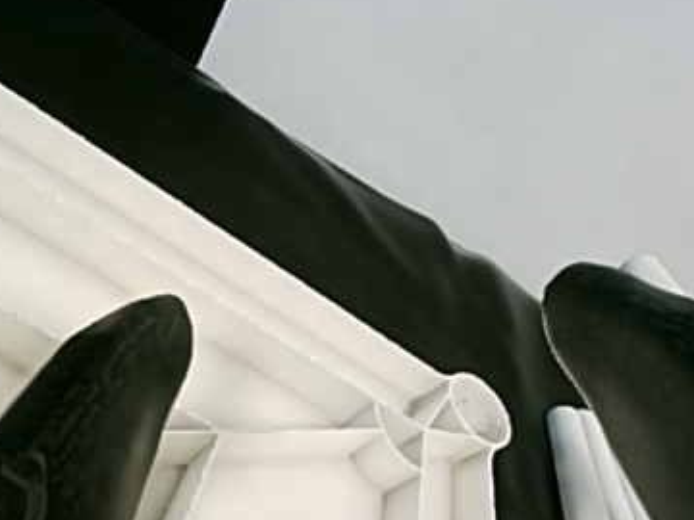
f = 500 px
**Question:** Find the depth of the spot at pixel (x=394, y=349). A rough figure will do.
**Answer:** 35 centimetres from the camera.

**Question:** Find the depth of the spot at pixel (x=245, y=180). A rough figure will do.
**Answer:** 45 centimetres from the camera.

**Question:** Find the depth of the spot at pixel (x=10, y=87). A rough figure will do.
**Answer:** 35 centimetres from the camera.

